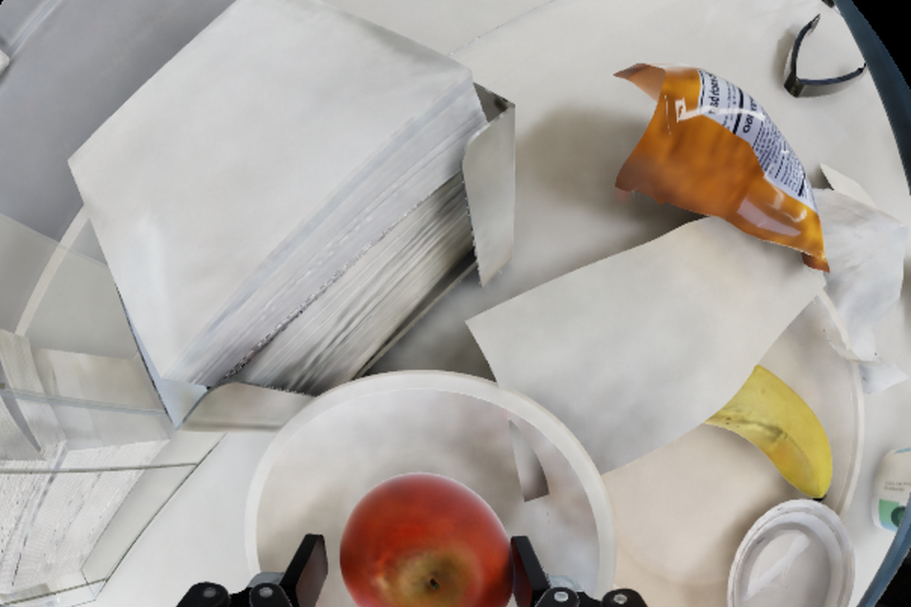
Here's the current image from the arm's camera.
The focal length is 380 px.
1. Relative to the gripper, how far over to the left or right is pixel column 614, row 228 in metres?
right by 0.113
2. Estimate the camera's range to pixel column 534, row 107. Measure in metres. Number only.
0.220
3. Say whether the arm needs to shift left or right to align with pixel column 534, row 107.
right
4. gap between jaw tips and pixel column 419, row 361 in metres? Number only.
0.092
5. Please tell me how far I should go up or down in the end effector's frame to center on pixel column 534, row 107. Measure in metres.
up by 0.246
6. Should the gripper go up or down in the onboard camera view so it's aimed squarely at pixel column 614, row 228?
up
